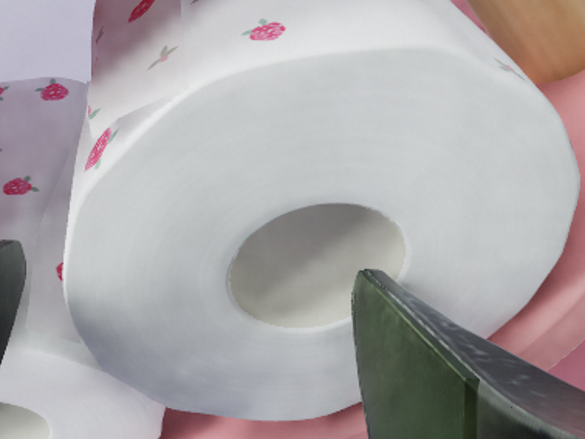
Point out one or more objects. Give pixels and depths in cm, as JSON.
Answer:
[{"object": "white paper towel roll", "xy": [302, 33], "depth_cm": 10.9}]

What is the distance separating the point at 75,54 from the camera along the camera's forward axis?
1.380 feet

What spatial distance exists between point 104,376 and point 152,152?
0.283 ft

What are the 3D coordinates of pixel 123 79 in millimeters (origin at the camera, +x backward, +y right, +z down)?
(-119, -33, -27)

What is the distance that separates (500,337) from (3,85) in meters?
0.186

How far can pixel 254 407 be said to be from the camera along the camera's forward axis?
168 millimetres

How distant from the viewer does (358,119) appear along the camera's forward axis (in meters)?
0.115

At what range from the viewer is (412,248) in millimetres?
141

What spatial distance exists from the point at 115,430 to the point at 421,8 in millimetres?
152

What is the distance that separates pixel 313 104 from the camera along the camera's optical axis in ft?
0.364

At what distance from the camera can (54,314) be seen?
0.165 m

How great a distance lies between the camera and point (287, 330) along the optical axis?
0.152 metres

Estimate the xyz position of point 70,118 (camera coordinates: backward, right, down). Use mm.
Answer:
(-216, -78, -36)

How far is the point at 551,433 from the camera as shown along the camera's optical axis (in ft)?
0.234
